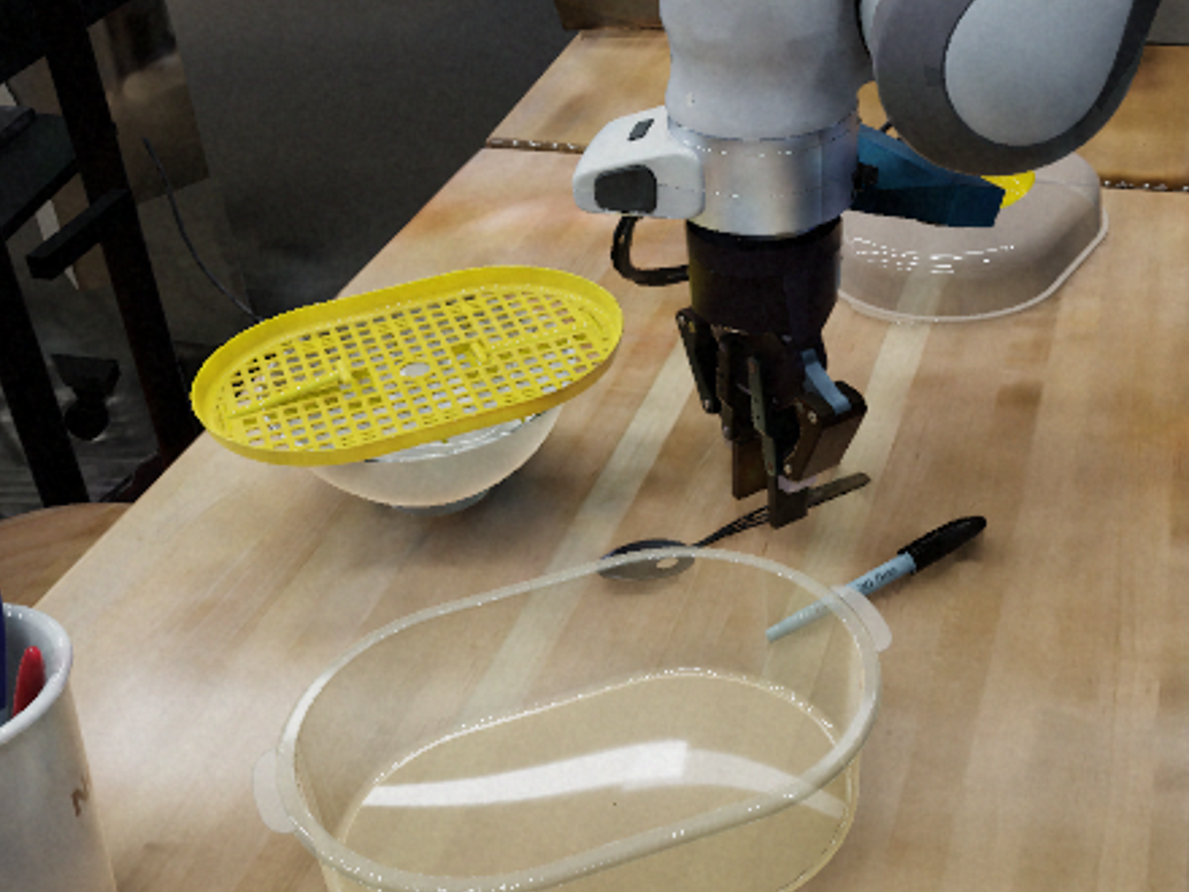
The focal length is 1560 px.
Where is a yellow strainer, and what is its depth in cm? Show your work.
Location: (236, 355)
Opposite edges: (197, 417), (624, 315)
Apparent size = sqrt((624 - 197)^2 + (417 - 315)^2) = 439 px
True size: about 23.7 cm
Depth = focal length * true size / apparent size = 1560 * 23.7 / 439 = 84.2 cm
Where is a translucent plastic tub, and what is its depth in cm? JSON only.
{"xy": [439, 777], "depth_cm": 70.6}
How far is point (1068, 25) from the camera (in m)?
0.58
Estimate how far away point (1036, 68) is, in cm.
58.1
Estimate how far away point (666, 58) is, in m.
1.45
